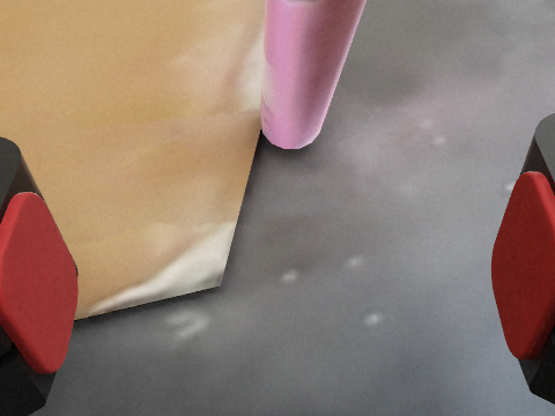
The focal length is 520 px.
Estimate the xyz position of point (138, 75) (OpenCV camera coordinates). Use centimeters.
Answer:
(-5.3, -5.1, 19.8)

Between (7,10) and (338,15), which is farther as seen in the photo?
(7,10)

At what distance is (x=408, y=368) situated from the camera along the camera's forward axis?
0.167m

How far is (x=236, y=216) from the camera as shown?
180mm

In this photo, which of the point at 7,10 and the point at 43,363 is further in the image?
the point at 7,10

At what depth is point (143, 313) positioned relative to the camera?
17.3 cm

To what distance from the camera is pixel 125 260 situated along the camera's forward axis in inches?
6.88

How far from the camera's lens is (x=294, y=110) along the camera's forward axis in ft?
0.520

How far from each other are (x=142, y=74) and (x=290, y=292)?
0.100 m

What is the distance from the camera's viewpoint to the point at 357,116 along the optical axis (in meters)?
0.197

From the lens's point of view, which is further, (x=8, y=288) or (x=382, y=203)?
(x=382, y=203)

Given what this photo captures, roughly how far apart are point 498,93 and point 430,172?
0.146 ft

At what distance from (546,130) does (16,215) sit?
106mm

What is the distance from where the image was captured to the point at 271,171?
0.189m

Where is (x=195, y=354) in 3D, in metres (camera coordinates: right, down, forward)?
(-0.026, 0.048, 0.168)

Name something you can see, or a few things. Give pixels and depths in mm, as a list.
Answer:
- pink marker (312, 39): 120 mm

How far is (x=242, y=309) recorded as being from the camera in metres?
0.173
